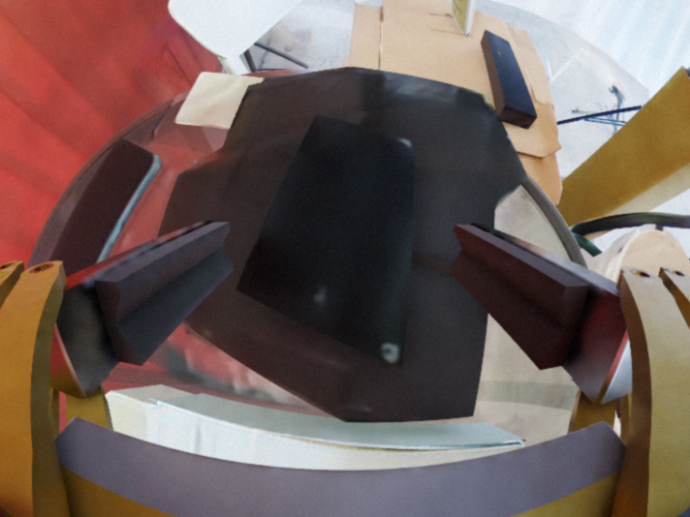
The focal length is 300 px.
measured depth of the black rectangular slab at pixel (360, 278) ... 13.1 centimetres
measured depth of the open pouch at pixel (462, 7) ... 36.7 centimetres
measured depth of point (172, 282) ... 7.6 centimetres
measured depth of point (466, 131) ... 18.0 centimetres
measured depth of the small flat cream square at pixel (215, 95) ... 22.3 centimetres
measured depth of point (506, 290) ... 7.7 centimetres
